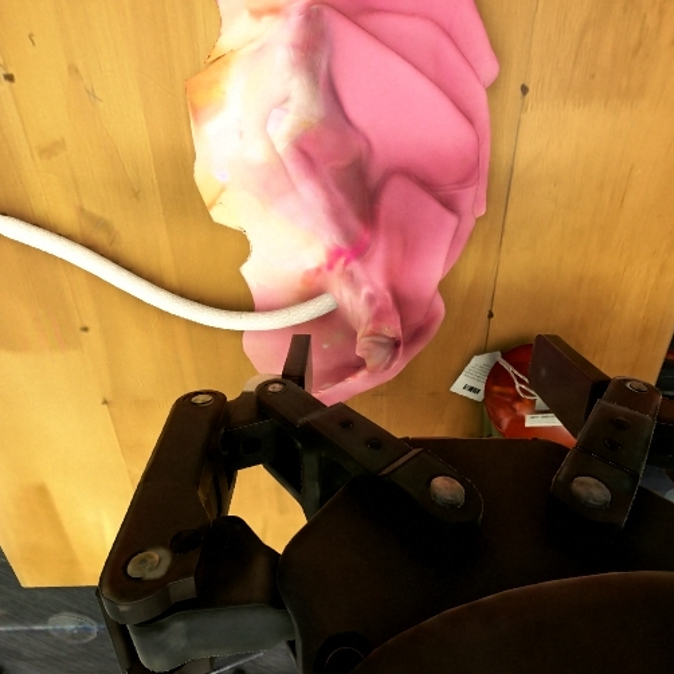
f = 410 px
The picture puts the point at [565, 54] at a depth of 23.7 centimeters.
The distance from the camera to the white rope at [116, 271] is 27.7 centimeters.
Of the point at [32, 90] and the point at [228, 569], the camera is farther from the point at [32, 90].
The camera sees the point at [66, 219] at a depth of 27.3 centimeters.
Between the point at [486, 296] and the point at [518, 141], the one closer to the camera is the point at [518, 141].
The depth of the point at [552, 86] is 24.4 centimeters.
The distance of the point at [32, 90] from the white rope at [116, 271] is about 11.1 centimeters.
